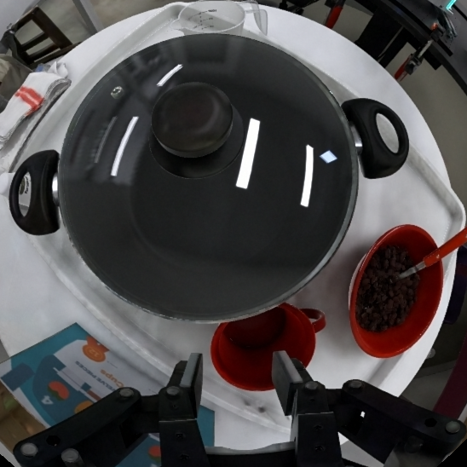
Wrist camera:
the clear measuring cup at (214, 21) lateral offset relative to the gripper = left by 2.3 cm
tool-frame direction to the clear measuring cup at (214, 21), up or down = up
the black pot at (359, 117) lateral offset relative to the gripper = right by 11.3 cm
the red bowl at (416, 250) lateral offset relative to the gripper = right by 24.6 cm
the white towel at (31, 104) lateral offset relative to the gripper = left by 30.8 cm
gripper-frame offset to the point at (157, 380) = left by 9.8 cm, down by 11.8 cm, forward by 14.0 cm
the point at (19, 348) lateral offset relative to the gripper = left by 37.4 cm
